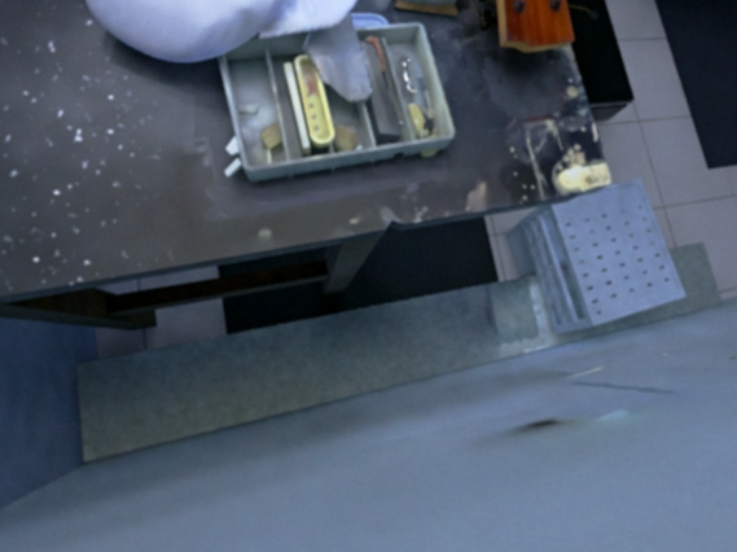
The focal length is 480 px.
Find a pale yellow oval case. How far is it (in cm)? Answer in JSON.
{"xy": [311, 84], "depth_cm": 41.7}
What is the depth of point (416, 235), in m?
1.301
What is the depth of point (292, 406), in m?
1.021
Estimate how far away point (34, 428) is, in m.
0.775
